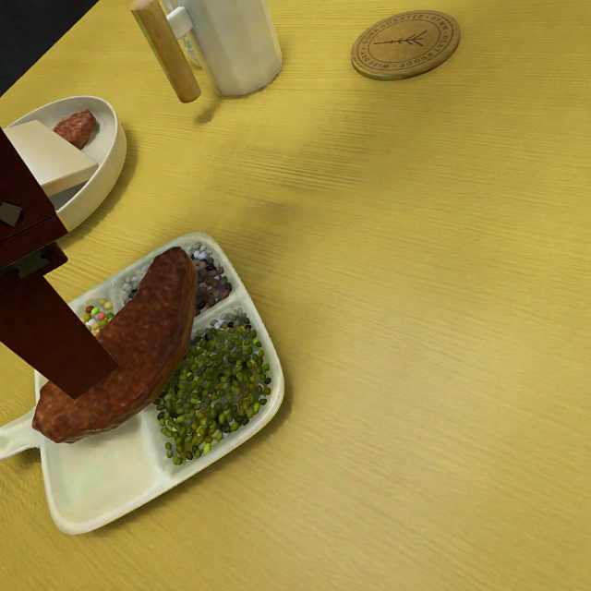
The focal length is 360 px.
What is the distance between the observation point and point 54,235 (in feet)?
0.281

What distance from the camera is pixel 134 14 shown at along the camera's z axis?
0.289 m

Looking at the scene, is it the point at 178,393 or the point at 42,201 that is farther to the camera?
the point at 178,393

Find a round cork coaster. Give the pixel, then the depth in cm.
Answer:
[393,53], 33.3 cm

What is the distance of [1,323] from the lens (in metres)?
0.116

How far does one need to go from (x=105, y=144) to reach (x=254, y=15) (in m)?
0.209

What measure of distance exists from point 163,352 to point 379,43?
0.342 metres

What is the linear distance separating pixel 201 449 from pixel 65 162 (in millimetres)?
320

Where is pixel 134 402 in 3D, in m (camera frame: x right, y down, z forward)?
(-0.094, 0.062, 0.210)

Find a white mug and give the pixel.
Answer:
(239,43)

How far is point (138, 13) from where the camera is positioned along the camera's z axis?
11.30 inches

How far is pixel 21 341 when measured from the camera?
0.409 ft

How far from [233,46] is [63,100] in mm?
225

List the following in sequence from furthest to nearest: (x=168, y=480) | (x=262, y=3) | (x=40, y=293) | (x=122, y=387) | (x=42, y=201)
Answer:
(x=262, y=3) > (x=122, y=387) > (x=168, y=480) > (x=40, y=293) > (x=42, y=201)

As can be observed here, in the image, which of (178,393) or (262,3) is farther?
(262,3)

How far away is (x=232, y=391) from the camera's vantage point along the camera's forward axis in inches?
8.57

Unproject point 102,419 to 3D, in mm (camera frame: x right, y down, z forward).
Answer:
(-112, 72, 210)

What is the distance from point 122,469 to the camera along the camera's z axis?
0.224 metres

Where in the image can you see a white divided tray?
[138, 467]

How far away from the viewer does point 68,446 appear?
236 mm
